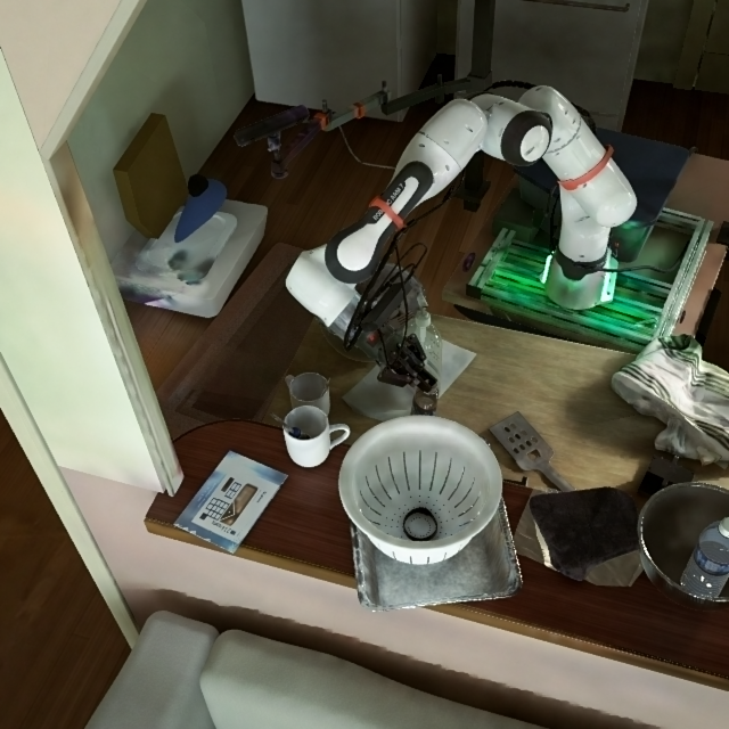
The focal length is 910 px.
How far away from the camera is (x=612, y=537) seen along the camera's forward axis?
5.139 feet

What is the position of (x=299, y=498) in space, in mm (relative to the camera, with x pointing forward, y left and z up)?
(1666, 120, -245)

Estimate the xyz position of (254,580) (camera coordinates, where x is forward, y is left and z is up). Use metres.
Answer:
(1.843, 0.223, -0.437)

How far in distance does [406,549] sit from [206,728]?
2.883 ft

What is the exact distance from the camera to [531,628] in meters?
1.488

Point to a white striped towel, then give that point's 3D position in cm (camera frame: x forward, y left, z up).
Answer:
(703, 415), at (191.5, -71.4, -10.7)

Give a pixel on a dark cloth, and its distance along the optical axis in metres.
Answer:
[576,524], 1.587 metres

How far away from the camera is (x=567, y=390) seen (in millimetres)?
2015

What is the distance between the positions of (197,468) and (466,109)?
83.8cm

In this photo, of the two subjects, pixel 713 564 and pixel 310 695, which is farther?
pixel 310 695

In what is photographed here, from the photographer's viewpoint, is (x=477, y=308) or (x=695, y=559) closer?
(x=695, y=559)

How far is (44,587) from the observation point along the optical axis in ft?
9.079

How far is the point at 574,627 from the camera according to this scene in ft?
4.861

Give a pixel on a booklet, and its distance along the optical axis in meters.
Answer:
(234, 496), 1.670 meters

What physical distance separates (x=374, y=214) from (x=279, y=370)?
5.668ft

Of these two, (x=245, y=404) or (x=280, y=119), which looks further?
(x=245, y=404)

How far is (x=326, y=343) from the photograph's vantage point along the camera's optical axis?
7.009 ft

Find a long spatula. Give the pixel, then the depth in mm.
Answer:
(505, 442), 1912 mm

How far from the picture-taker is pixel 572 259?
2.118 m

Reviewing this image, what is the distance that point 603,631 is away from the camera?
4.838 feet

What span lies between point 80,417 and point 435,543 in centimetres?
65.2
